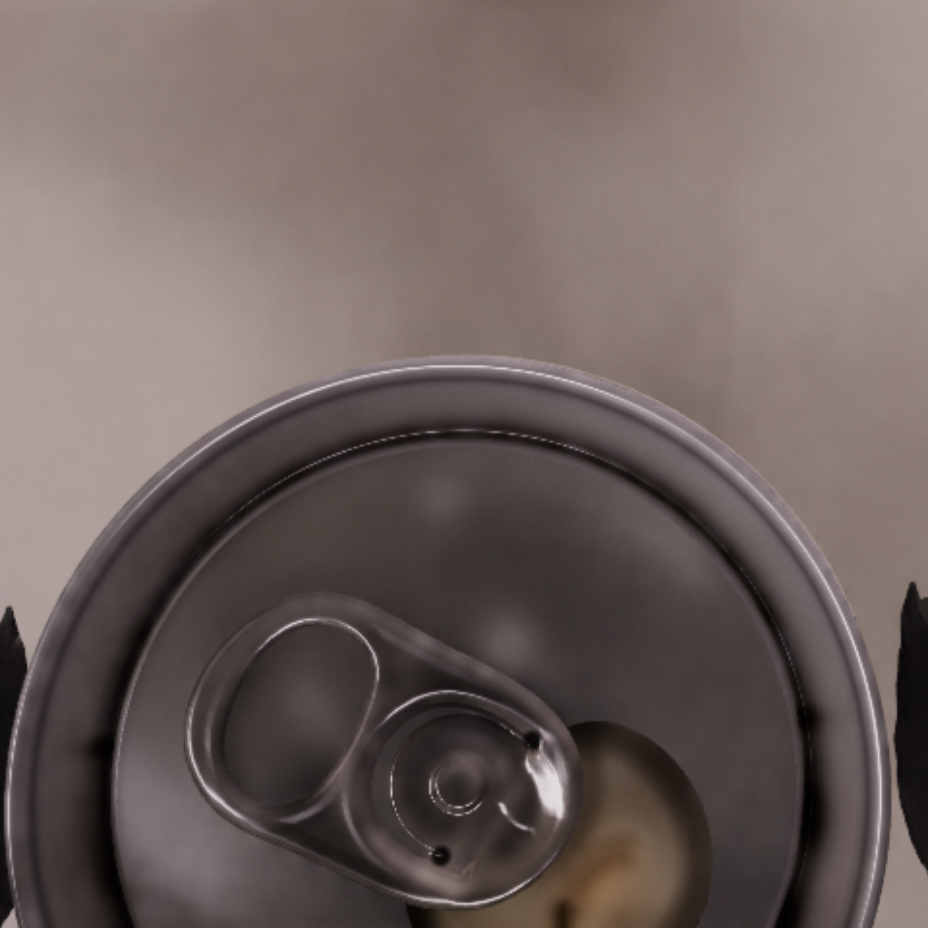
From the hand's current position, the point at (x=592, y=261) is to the right.
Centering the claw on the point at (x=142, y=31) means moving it 6.3 centimeters to the left and 4.2 centimeters up.
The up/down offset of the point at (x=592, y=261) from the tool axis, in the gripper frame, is 0.5 centimeters up.
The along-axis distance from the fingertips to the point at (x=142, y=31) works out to 15.5 centimeters.
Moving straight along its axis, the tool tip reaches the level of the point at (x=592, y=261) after 13.5 centimeters.
